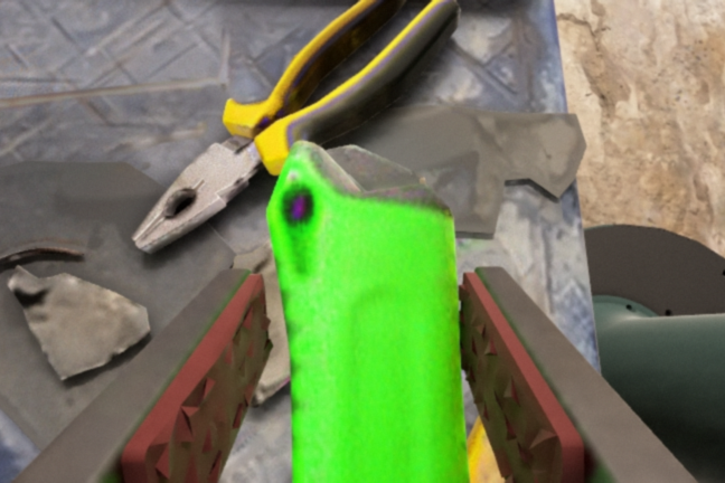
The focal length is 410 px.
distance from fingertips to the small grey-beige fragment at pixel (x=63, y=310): 16 cm
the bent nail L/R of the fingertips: Left
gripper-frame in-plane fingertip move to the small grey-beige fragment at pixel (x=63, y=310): 13 cm left, 5 cm down
